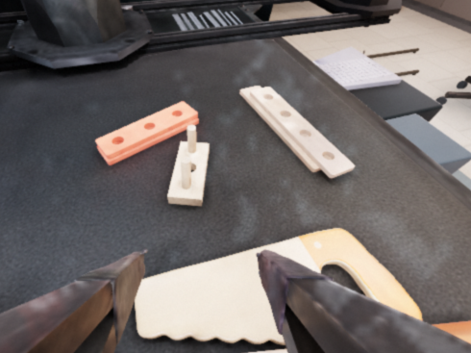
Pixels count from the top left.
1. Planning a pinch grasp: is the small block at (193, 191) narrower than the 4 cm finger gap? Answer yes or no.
yes
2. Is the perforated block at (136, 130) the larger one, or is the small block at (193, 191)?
the perforated block
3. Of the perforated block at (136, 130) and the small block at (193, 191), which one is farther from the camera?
the perforated block
